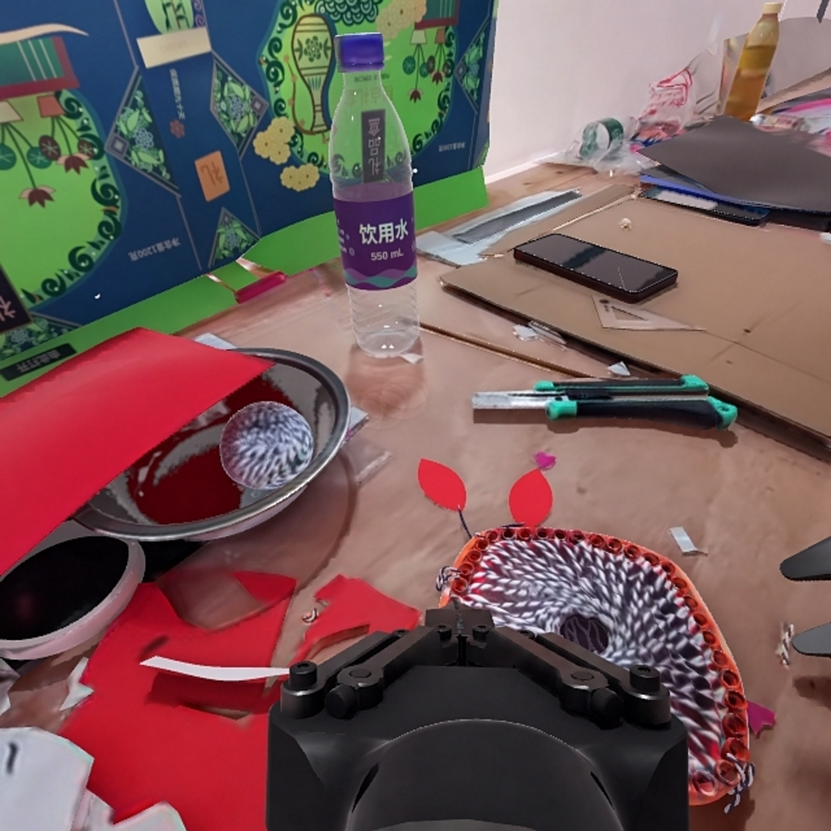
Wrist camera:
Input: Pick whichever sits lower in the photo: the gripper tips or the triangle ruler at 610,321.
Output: The gripper tips.
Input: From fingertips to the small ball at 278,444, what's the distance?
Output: 5.1 in.
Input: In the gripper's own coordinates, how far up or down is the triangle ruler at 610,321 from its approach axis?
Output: Up by 7.2 in.
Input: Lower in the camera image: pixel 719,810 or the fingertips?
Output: Pixel 719,810.
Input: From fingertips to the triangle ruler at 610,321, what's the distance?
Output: 12.6 in.
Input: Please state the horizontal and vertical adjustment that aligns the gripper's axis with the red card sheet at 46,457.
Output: Left by 9.0 in and up by 2.6 in.
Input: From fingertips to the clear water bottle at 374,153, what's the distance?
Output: 11.6 in.
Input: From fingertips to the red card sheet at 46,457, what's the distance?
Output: 9.5 in.
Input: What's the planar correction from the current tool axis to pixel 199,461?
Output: Left by 6.5 in and up by 2.4 in.
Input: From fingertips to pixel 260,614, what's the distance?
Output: 4.0 in.
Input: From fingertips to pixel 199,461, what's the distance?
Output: 8.0 in.
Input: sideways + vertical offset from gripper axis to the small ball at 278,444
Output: Left by 3.8 in and up by 2.8 in.
